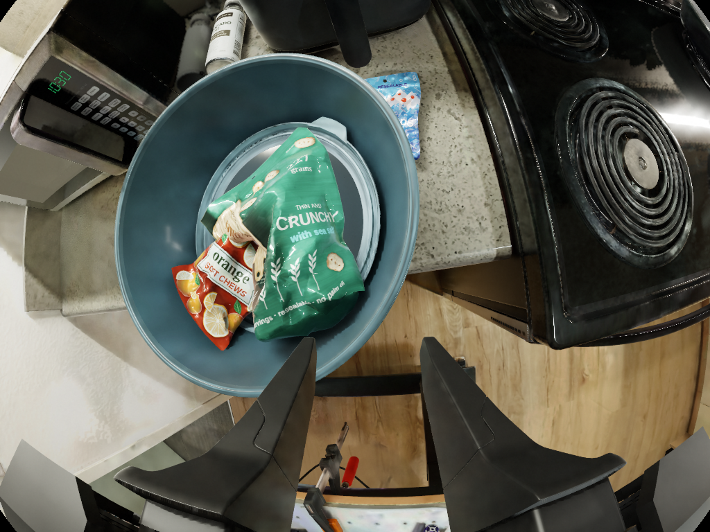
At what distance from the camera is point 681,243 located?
19.5 cm

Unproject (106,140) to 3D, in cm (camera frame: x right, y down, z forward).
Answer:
(-33.6, -17.0, 27.6)

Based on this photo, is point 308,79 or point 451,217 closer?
point 308,79

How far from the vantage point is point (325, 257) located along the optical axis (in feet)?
0.771

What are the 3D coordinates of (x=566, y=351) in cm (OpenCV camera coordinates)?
(92.1, 37.2, 102.6)

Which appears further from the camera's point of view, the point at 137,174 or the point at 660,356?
the point at 660,356

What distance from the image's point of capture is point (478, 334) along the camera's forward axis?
1105mm

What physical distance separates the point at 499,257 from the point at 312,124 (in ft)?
0.795

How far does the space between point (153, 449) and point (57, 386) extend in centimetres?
131.3

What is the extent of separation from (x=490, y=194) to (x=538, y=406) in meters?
1.213

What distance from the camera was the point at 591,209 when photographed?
0.225 m

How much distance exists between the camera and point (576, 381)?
100.7 cm

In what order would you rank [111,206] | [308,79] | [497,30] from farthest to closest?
1. [111,206]
2. [497,30]
3. [308,79]

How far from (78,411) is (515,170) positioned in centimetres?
93.0

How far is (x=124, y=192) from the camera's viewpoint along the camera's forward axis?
240 millimetres

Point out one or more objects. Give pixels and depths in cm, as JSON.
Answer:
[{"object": "white bottle", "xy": [220, 55], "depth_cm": 31.5}, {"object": "red snack bag", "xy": [206, 298], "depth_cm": 26.3}, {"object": "green snack bag", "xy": [286, 187], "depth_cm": 23.0}]

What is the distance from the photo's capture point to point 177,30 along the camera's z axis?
0.869 feet

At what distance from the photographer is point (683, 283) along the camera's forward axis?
19.6cm
